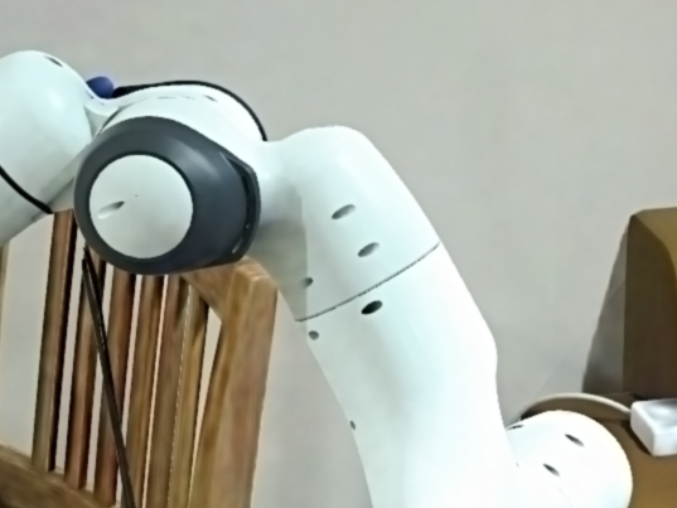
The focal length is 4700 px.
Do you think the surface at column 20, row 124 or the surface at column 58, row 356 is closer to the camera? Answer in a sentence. In this photo, of the surface at column 20, row 124 and the surface at column 58, row 356, the one closer to the camera is the surface at column 20, row 124.
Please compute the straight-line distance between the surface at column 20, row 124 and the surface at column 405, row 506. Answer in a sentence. The surface at column 20, row 124 and the surface at column 405, row 506 are 1.2 ft apart.
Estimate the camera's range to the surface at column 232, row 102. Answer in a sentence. The surface at column 232, row 102 lies at roughly 10.3 ft from the camera.
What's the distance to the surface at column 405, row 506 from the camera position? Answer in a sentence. Seen from the camera, the surface at column 405, row 506 lies at a depth of 10.0 ft.
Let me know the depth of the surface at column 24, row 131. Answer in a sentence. Seen from the camera, the surface at column 24, row 131 lies at a depth of 10.1 ft.
